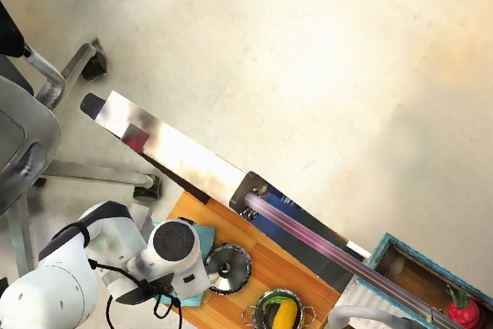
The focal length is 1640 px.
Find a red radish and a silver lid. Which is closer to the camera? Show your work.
Red radish: at (465, 306), depth ≈ 265.8 cm
Silver lid: at (227, 265), depth ≈ 304.8 cm
Depths: 265.8 < 304.8
Closer: red radish
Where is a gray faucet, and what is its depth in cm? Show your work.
Position in the image: (339, 321)
Edges: (328, 317), (397, 317)
Apparent size = 397 - 328 = 69 px
Real size ≈ 11.8 cm
Distance = focal length · real size / apparent size = 1640 · 11.8 / 69 = 280.5 cm
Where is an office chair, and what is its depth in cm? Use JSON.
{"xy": [13, 152], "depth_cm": 340.5}
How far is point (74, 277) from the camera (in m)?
2.555
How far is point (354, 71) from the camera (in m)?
3.731
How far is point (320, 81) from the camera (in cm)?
375.9
